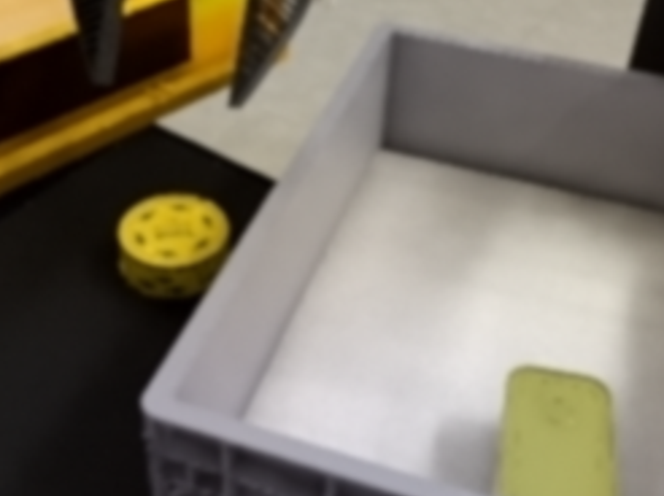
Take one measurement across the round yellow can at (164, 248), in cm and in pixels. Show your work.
Physical size ≈ 7.0 cm
Edge pixels: (122, 248), (229, 248)
Apparent size = 229 - 122 = 107 px
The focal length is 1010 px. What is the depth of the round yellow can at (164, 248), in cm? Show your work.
Distance = focal length × physical size / apparent size = 1010 × 7.0 / 107 = 66.1 cm
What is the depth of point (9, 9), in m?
0.95
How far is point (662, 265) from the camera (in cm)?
69.8
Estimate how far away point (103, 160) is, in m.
0.78
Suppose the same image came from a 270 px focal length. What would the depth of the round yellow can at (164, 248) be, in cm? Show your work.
Distance = focal length × physical size / apparent size = 270 × 7.0 / 107 = 17.7 cm
